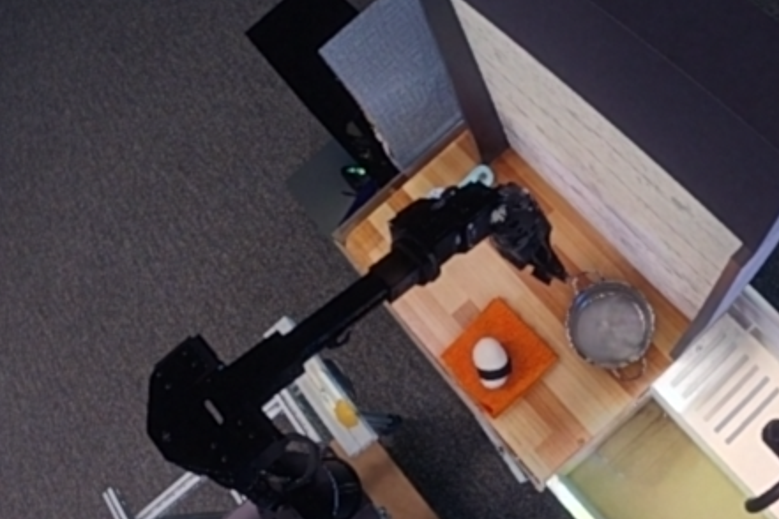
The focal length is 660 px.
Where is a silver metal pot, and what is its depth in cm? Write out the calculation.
Location: (599, 322)
Edges: (600, 366), (618, 280)
Size in pixels = √((618 - 600)² + (366 - 280)²) = 88 px
Real size ≈ 9.7 cm
Depth = focal length · real size / size in pixels = 660 · 9.7 / 88 = 72.7 cm
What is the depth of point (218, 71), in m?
1.728
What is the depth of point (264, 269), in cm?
146.2
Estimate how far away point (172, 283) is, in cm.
151.5
